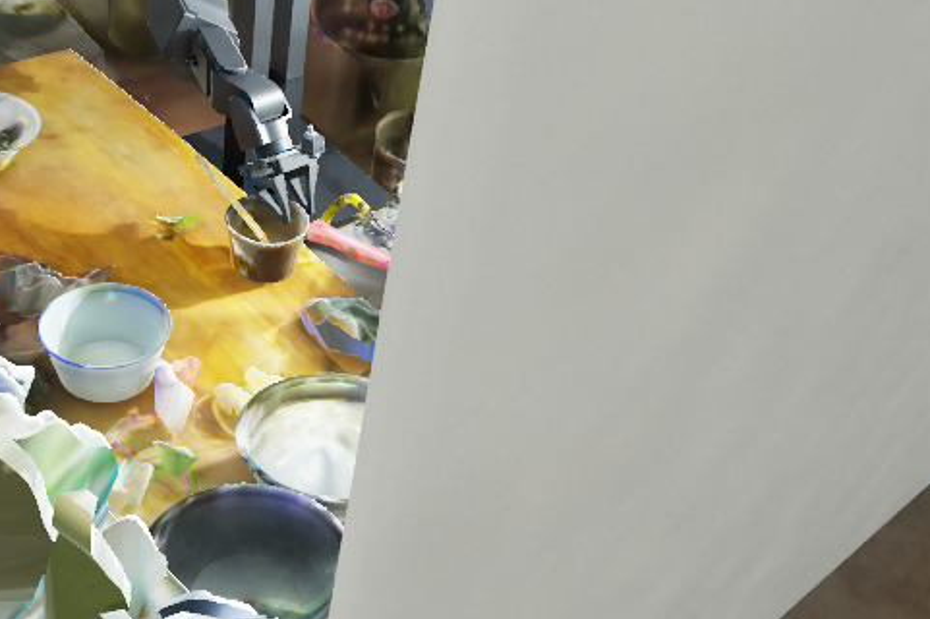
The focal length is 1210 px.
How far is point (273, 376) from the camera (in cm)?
167.0
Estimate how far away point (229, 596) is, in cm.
141.8
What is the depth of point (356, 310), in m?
1.783
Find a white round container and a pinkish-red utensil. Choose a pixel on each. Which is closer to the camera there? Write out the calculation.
White round container: at (113, 351), depth ≈ 167.0 cm
Pinkish-red utensil: at (374, 256), depth ≈ 201.5 cm
Comparison: 167.0 < 201.5
Answer: white round container
